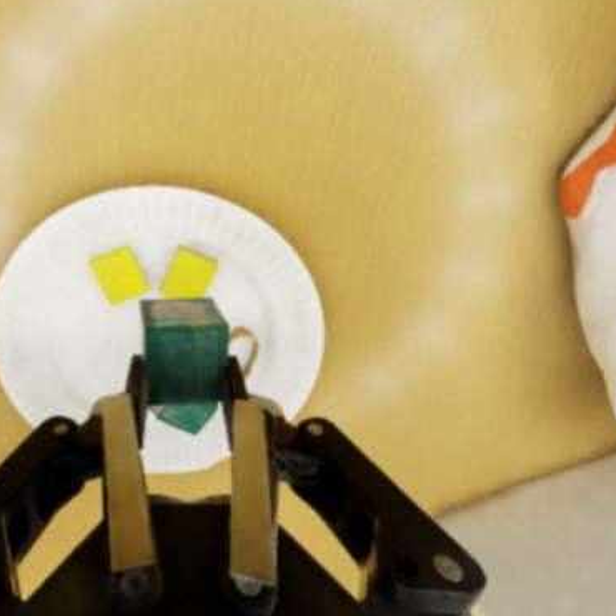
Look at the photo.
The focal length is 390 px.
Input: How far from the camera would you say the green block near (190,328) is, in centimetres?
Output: 15.1
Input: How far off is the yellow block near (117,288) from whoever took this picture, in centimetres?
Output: 22.4
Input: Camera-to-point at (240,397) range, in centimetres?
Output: 15.0
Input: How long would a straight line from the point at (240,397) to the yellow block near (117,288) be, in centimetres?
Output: 13.0
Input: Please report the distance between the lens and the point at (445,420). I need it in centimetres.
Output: 37.0
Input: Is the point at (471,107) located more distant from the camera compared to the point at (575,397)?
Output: no
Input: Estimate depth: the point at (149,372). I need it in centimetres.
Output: 15.1
